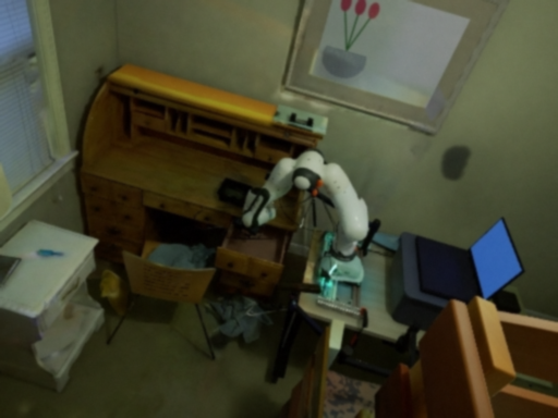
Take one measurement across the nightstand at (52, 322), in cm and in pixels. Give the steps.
Real span ≈ 84.1 cm
Opposite edges: (52, 225), (52, 388)
Apparent span = 388 − 225 = 163 px
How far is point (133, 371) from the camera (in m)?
2.183
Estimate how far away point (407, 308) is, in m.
1.771
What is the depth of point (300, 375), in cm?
237.9
